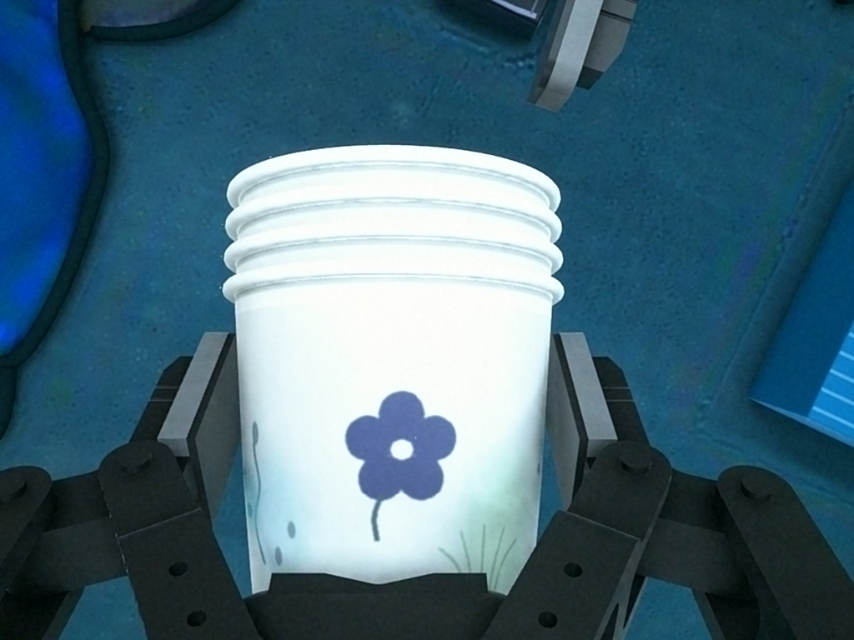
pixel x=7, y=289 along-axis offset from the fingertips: 165 mm
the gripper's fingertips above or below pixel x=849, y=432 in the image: Above
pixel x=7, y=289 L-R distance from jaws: 179 mm left
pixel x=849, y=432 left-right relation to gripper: Right
